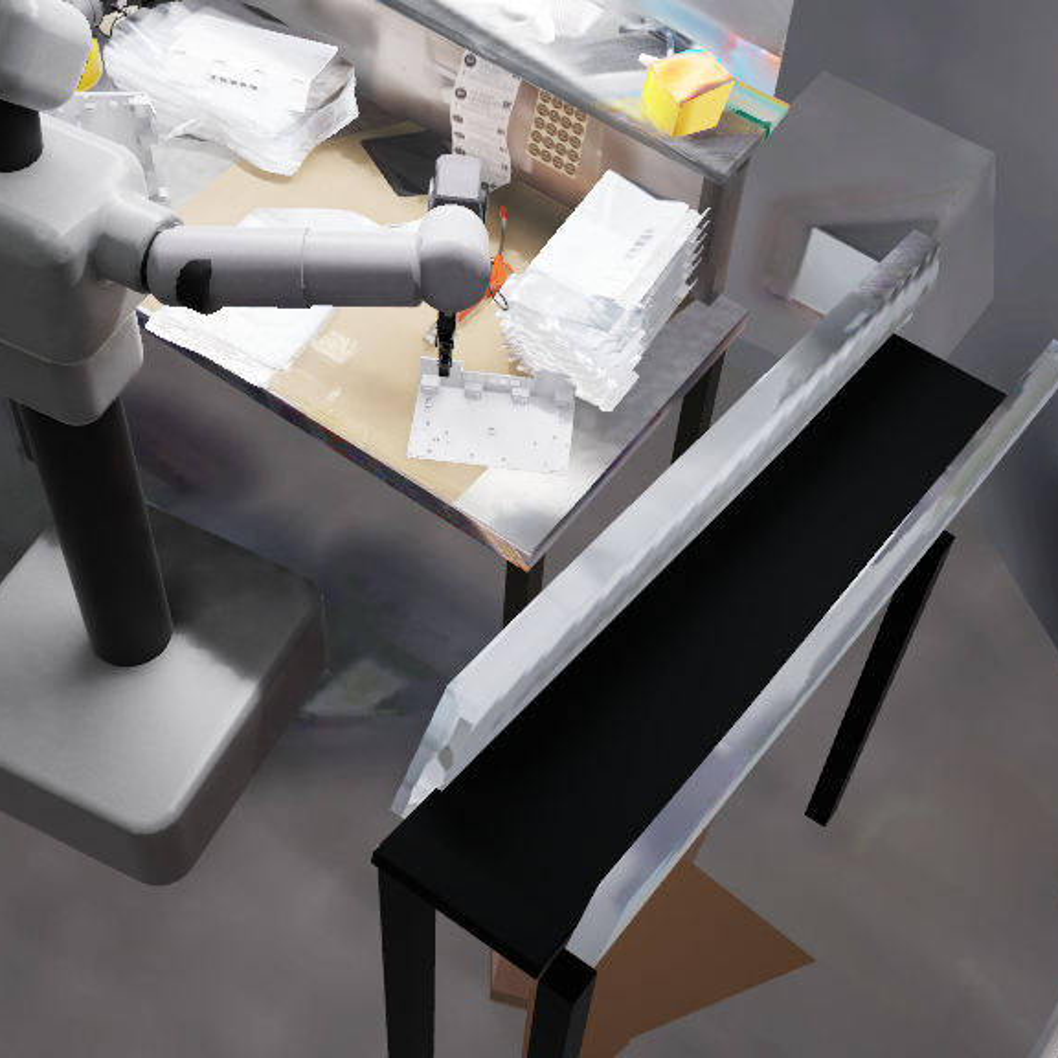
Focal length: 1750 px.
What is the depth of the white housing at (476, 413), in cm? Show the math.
Physical span ≈ 22.0 cm
Endpoints: (415, 407), (572, 424)
Apparent span = sqrt((572 - 415)^2 + (424 - 407)^2) = 158 px
Depth = focal length * physical span / apparent span = 1750 * 22.0 / 158 = 243.7 cm
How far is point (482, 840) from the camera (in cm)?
163.2
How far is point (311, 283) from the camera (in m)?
1.918
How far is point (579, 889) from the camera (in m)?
1.615
